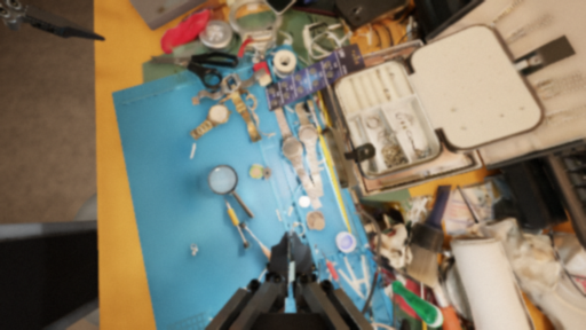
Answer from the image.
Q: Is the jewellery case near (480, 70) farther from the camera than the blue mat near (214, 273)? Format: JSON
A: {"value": false}
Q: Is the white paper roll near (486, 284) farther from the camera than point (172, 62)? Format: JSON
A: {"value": false}
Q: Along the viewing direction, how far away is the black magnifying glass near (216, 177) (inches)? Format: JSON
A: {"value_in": 13.7}
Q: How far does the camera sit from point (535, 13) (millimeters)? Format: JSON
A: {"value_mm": 245}
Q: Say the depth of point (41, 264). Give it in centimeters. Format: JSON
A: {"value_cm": 35.5}
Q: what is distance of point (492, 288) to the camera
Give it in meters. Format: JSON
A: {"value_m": 0.278}
